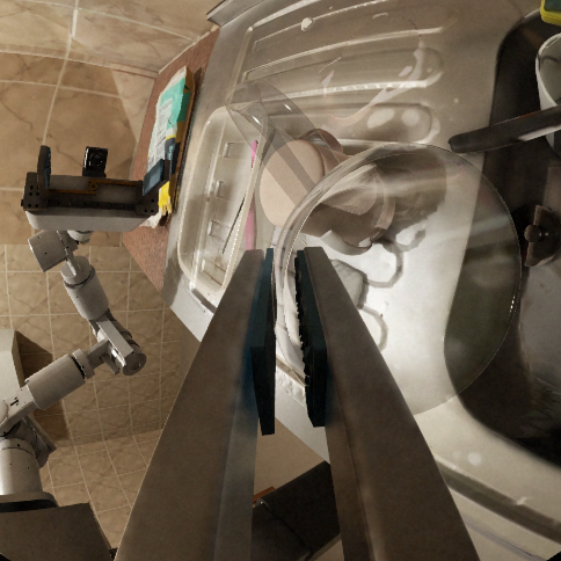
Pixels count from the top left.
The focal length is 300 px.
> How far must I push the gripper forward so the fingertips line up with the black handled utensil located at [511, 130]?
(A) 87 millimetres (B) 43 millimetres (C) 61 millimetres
A
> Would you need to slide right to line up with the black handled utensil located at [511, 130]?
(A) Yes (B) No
A
